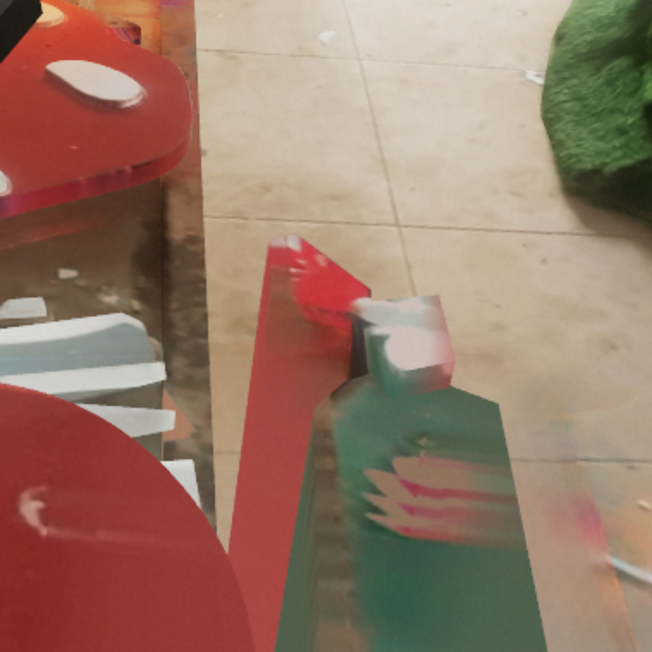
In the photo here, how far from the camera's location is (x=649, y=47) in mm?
2043

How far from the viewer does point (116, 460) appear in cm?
58.1

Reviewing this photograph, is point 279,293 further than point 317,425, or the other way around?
point 279,293

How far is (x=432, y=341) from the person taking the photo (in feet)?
2.892

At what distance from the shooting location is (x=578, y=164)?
6.507 ft

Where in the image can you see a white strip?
(33, 381)

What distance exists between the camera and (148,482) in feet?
1.882

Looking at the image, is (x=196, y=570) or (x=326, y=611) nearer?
(x=196, y=570)

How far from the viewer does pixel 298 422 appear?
0.947 meters

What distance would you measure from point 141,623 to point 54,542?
0.048 meters

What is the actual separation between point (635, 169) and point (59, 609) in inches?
60.57

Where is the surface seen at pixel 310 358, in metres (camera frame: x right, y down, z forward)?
(-0.009, 0.020, 0.916)

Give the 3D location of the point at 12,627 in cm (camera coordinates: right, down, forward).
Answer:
(-10.5, 10.1, 51.1)

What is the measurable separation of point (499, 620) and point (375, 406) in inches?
6.30

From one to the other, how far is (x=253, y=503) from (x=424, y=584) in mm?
253

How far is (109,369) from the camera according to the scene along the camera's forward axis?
0.680 metres

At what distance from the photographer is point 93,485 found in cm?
56.8

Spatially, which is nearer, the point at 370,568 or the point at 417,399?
the point at 370,568
